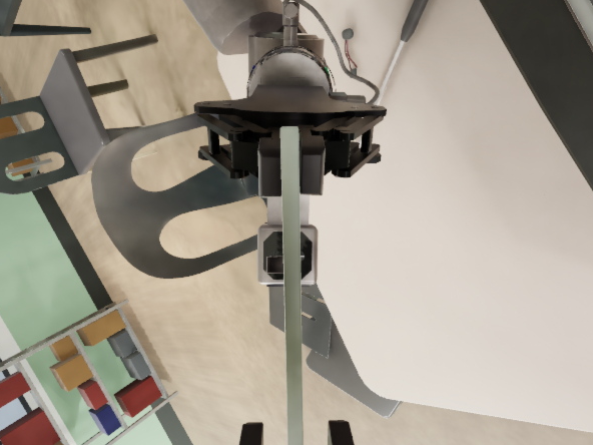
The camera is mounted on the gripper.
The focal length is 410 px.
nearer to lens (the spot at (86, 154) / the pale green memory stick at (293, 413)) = the pale green memory stick at (293, 413)
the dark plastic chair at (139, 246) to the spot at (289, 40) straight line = 84.6 centimeters
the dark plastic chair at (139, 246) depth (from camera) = 101.5 centimeters
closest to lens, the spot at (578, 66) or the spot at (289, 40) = the spot at (578, 66)
